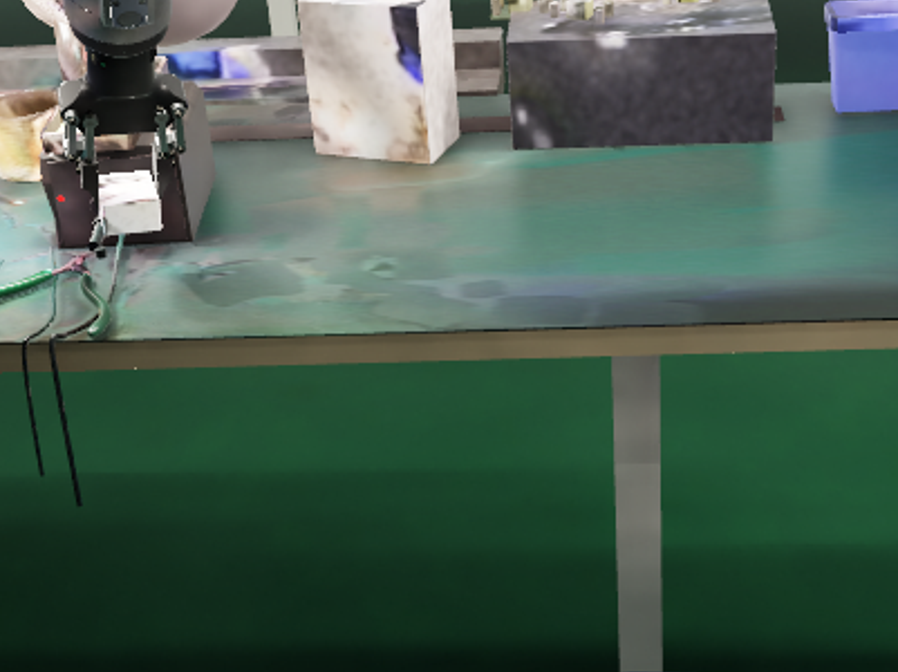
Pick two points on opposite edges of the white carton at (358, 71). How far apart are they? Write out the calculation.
Real size: about 13.7 cm
Endpoints: (306, 76), (454, 64)
Size in pixels = sqrt((454 - 306)^2 + (76 - 64)^2) = 148 px
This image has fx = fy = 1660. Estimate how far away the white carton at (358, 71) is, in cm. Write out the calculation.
Depth = focal length * real size / size in pixels = 1660 * 13.7 / 148 = 153.7 cm
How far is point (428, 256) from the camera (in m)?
1.38
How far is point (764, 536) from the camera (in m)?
2.25
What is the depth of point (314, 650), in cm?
209.3
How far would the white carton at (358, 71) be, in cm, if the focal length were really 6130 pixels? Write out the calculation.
Depth = focal length * real size / size in pixels = 6130 * 13.7 / 148 = 567.4 cm
